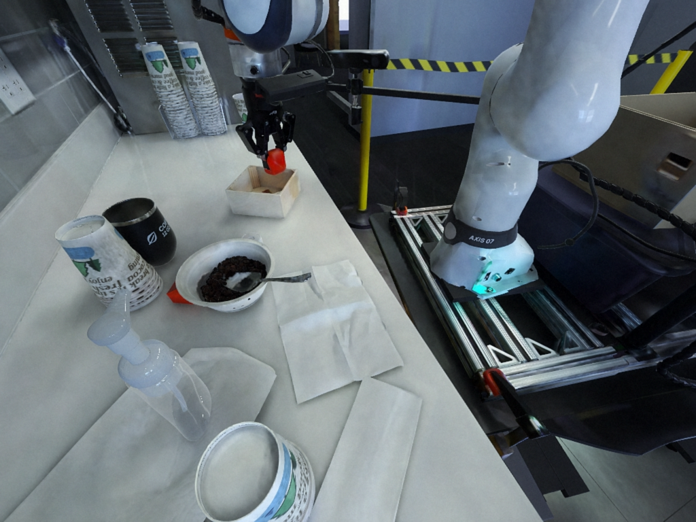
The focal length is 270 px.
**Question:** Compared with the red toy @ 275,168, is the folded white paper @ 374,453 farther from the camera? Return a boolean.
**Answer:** False

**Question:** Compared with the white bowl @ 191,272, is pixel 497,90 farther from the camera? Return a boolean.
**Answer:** False

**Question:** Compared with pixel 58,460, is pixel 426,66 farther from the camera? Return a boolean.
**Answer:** True

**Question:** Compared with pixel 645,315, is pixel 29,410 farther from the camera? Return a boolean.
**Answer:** False

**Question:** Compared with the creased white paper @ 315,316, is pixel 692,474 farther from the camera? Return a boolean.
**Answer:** True

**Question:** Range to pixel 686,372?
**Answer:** 49 centimeters.

